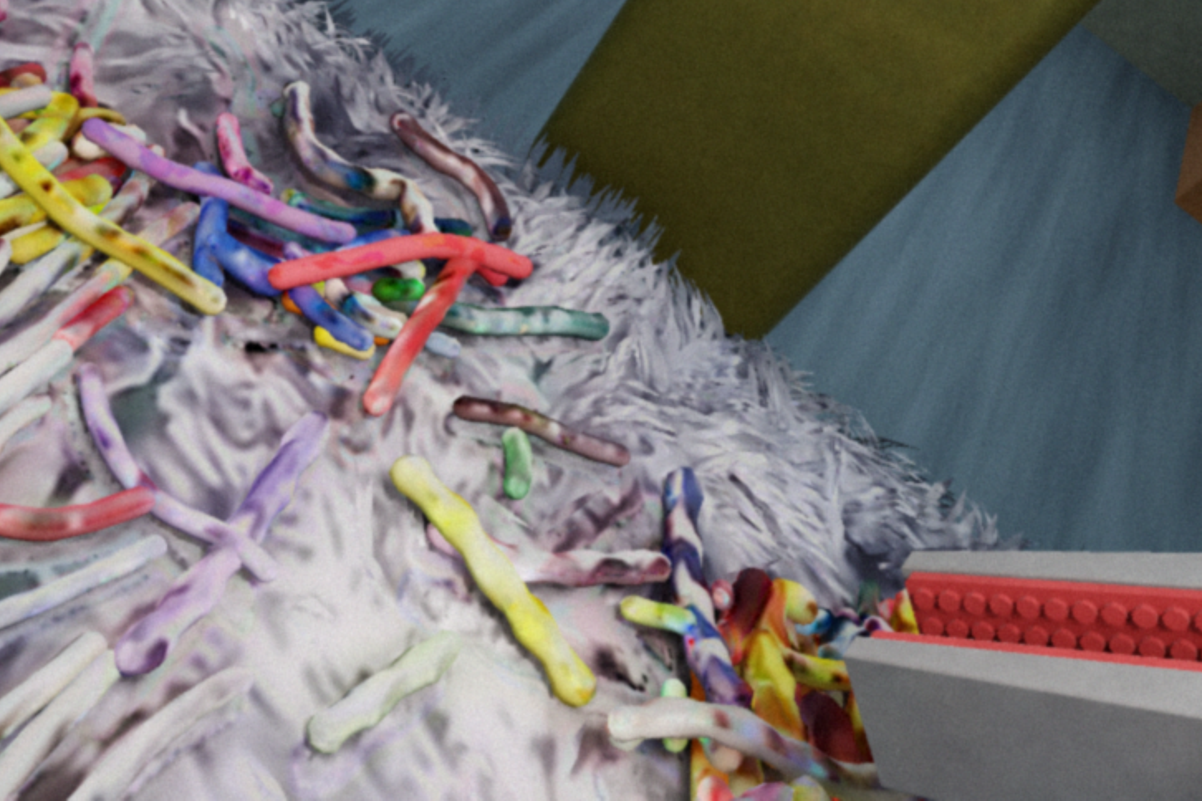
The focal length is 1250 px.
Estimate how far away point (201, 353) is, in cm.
29.0
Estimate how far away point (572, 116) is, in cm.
55.9
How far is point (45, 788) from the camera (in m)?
0.219
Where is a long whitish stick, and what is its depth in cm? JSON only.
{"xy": [191, 712], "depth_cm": 23.3}
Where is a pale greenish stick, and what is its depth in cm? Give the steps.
Position in the image: (378, 699)
Edge pixels: (311, 744), (459, 638)
Apparent size = sqrt((459 - 311)^2 + (744 - 638)^2) = 182 px
True size ≈ 3.9 cm
Depth = focal length * true size / apparent size = 1250 * 3.9 / 182 = 26.8 cm
